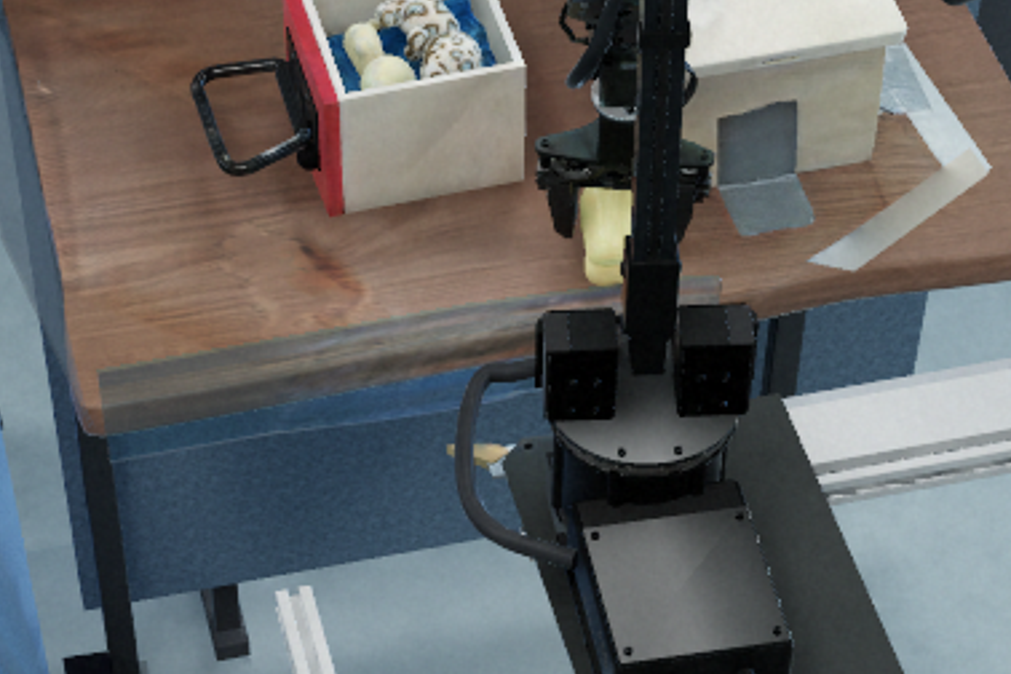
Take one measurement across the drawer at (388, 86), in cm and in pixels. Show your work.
Real span ≈ 19.9 cm
Endpoints: (201, 122), (524, 60)
Span in pixels = √((524 − 201)² + (122 − 60)²) = 329 px
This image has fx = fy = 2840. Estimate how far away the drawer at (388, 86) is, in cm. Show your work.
Distance from the camera = focal length × real span ÷ span in pixels = 2840 × 19.9 ÷ 329 = 171.8 cm
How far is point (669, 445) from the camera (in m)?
1.424
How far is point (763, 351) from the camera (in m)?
2.270
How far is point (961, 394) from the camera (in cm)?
157.8
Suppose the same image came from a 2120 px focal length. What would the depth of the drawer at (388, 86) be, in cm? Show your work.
Distance from the camera = focal length × real span ÷ span in pixels = 2120 × 19.9 ÷ 329 = 128.2 cm
